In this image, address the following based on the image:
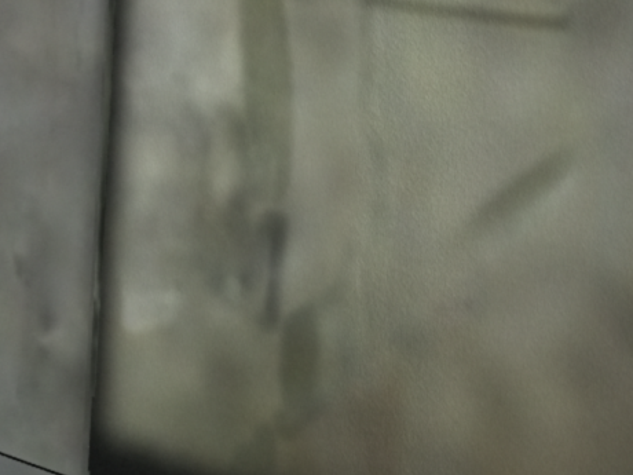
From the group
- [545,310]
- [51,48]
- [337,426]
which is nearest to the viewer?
[545,310]

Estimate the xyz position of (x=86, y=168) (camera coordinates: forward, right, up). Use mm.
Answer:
(4226, -462, 138)

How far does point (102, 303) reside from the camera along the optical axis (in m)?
4.246

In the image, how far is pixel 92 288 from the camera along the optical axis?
4257 millimetres

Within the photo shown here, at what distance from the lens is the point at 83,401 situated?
14.155ft

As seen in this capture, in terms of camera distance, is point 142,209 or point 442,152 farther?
point 142,209

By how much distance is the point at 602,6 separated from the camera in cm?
346.7

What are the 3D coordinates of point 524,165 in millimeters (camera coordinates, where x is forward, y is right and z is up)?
(3597, 355, 122)

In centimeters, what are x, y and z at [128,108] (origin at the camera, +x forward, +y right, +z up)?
(413.4, -36.9, 25.4)

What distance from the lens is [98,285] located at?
4245 mm

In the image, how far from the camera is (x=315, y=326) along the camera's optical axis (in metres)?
3.919

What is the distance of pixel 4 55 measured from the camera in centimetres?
432.5

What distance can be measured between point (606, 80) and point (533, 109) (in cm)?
15.0

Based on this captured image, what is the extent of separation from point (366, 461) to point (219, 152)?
65.0 centimetres

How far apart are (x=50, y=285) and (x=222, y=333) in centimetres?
46.2

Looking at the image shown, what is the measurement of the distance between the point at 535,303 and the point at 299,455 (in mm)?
622

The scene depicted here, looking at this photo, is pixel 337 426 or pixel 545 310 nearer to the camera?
pixel 545 310

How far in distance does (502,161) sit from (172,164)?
75.5 centimetres

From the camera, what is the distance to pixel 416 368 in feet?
12.436

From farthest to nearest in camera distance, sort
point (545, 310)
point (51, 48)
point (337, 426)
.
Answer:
point (51, 48), point (337, 426), point (545, 310)

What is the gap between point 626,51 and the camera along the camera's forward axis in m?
3.450

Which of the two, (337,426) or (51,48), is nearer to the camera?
(337,426)

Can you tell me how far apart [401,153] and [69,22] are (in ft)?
2.736
